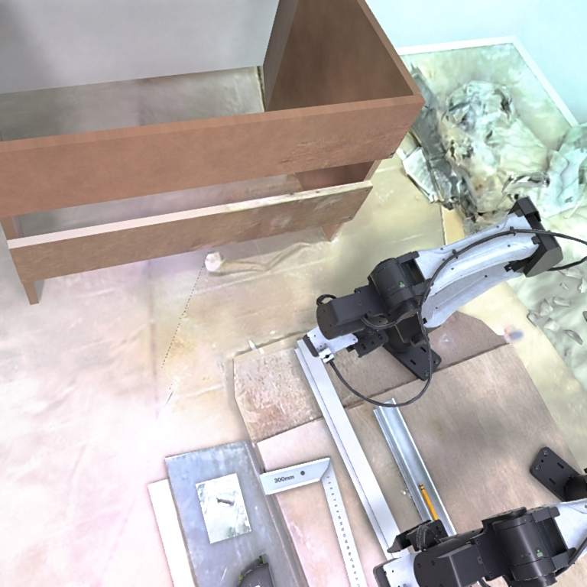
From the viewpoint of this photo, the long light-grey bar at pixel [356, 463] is 104.4 centimeters away.
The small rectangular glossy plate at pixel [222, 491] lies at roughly 102.2 centimeters from the camera.
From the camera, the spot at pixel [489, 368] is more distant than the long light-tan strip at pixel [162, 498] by 22.9 centimeters.
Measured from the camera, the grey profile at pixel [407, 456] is 109.1 centimeters away.
